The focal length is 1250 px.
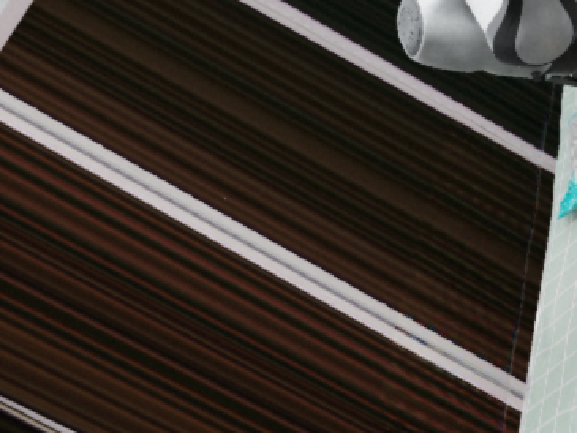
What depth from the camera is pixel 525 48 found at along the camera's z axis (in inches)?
49.54

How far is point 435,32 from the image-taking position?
1338 millimetres

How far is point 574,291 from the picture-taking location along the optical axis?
1888 mm

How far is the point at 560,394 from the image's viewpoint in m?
1.76
